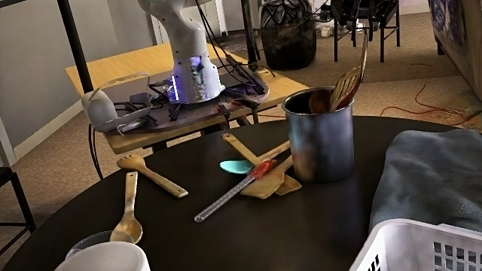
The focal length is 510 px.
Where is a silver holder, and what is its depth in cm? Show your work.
Location: (324, 136)
Opposite edges: (288, 135), (353, 135)
Size in the image = 353 - 288 = 65 px
True size: about 12.8 cm
Distance from the camera = focal length * true size / size in the image = 510 * 12.8 / 65 = 100.4 cm
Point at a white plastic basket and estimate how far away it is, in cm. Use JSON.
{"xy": [400, 238], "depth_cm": 67.6}
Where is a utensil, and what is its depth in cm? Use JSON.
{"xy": [208, 211], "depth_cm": 97.8}
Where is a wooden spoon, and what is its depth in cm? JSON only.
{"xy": [135, 229], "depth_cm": 96.2}
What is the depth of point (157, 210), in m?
1.029
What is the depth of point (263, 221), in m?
0.933
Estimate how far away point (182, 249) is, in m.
0.892
